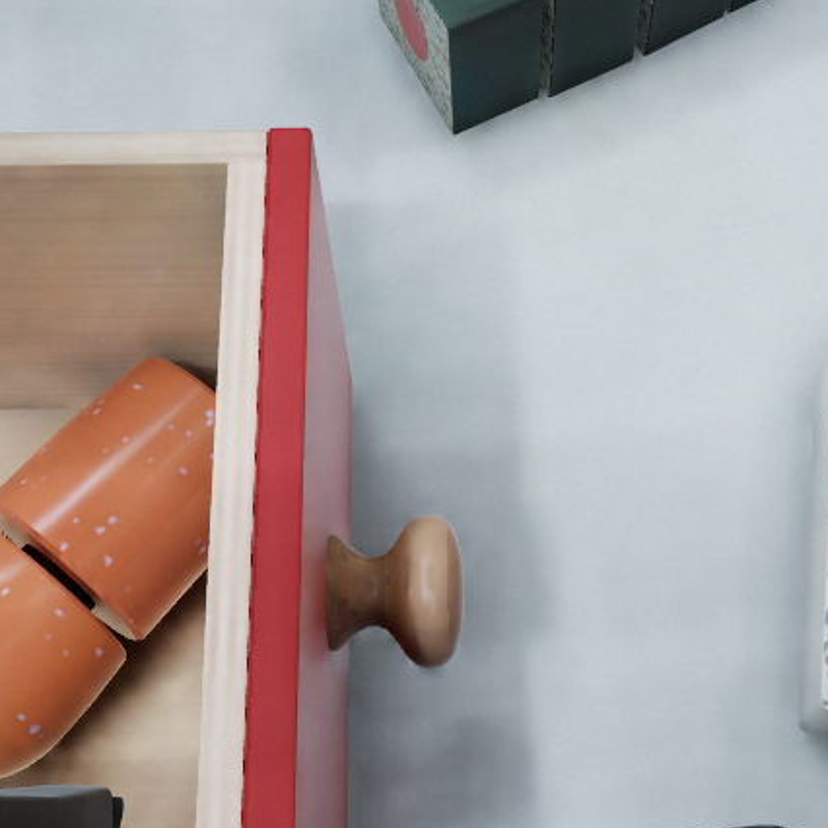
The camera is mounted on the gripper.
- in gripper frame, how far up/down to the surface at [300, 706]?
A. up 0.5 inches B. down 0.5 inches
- B
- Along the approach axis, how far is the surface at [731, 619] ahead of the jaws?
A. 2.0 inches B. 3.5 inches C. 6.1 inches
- C
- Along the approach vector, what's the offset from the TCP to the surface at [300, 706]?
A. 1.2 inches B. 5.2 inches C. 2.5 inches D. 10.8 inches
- C
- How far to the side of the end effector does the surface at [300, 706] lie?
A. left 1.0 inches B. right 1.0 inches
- A
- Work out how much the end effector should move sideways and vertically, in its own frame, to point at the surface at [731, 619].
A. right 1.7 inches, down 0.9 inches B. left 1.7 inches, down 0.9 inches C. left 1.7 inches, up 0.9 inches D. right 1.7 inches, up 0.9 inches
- A
